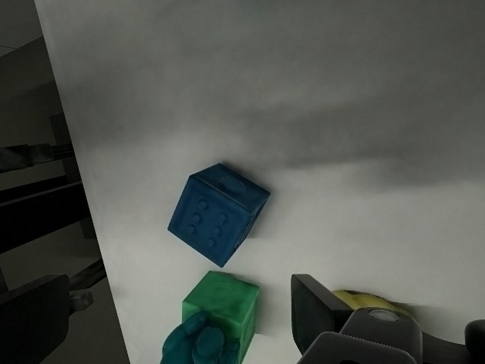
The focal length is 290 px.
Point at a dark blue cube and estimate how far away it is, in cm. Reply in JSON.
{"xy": [234, 210], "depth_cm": 20.2}
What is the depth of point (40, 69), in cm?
139.1
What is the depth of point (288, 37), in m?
0.212
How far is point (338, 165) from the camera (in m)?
0.217
